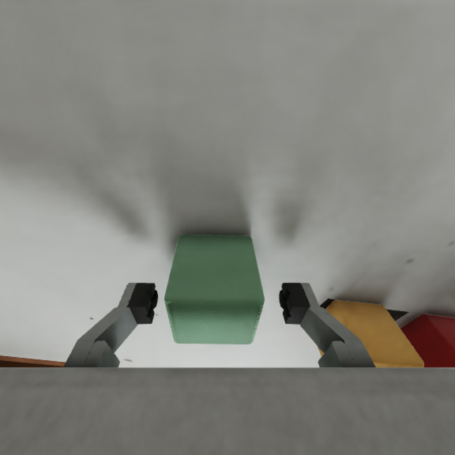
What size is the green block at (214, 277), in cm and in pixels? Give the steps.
Real span ≈ 6.4 cm
Endpoints: (214, 235), (214, 344)
Span in pixels = 344 - 235 = 109 px
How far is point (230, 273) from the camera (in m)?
0.105
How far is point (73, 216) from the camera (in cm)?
12.2
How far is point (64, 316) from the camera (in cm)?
19.3
